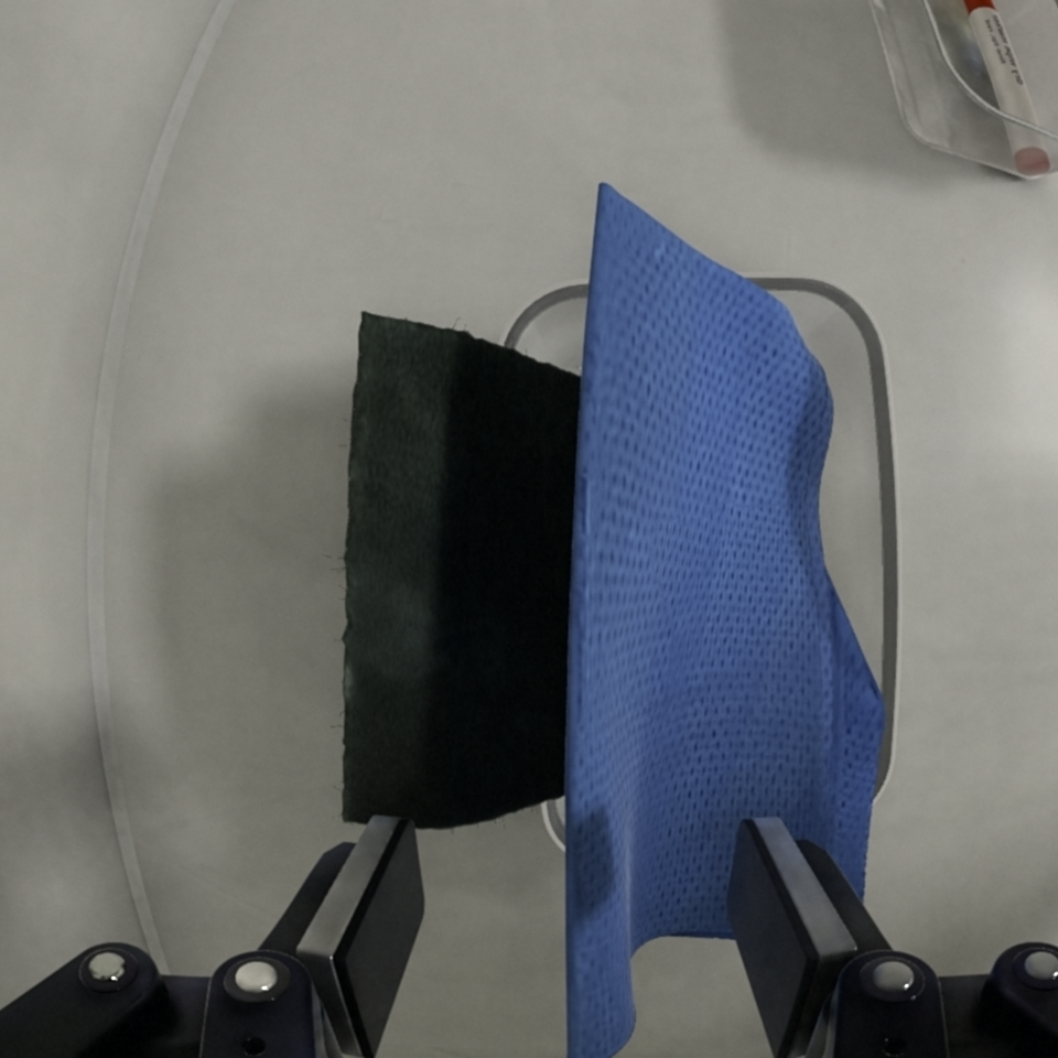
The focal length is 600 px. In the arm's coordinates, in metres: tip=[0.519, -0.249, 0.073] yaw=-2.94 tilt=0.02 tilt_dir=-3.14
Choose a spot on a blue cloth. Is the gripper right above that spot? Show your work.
Blue cloth: at (682, 364)
Where the gripper would land: (575, 839)
Offset right in the image ≈ 0.025 m
Offset up in the image ≈ 0.092 m
Image right, in the arm's axes = (cos(yaw), sin(yaw)) = (cos(-2.94), sin(-2.94)) = (-0.980, -0.200)
Image up, in the arm's axes = (-sin(yaw), cos(yaw)) = (0.200, -0.980)
Move = offset right · image right + offset up · image up = 0.025 · (-0.980, -0.200) + 0.092 · (0.200, -0.980) = (-0.006, -0.095) m
New position = tip + move = (0.519, -0.249) + (-0.006, -0.095) = (0.513, -0.344) m
Length of the move = √((-0.006)² + (-0.095)²) = 0.095 m
Lined up (within 0.02 m)? 0.095 ≥ 0.02, so no
